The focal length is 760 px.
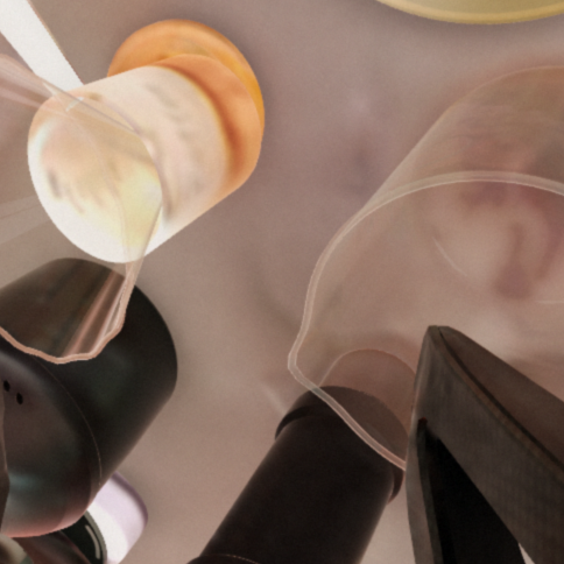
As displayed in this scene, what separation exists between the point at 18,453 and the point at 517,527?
0.279 meters

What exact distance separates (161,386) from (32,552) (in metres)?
0.149

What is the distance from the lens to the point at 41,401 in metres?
0.311

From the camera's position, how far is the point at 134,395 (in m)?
0.358

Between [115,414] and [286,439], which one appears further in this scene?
[115,414]

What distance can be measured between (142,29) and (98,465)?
18.8 centimetres

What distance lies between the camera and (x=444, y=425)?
8.5 cm

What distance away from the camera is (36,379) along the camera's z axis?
0.313 m

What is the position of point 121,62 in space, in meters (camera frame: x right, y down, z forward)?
(-0.067, -0.092, 0.318)

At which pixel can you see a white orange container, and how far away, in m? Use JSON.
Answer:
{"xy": [211, 121], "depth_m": 0.272}

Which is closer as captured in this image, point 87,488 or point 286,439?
point 286,439

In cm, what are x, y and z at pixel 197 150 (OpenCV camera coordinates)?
(-2.9, -4.5, 26.3)

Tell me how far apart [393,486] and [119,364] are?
137 millimetres

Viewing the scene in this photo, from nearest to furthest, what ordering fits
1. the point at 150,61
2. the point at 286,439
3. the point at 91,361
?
the point at 286,439
the point at 150,61
the point at 91,361

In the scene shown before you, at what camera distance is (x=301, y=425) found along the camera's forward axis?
0.298m

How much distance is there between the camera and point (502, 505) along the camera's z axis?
0.226 feet

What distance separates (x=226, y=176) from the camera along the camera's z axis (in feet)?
0.934

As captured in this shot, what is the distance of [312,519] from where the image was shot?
0.838ft
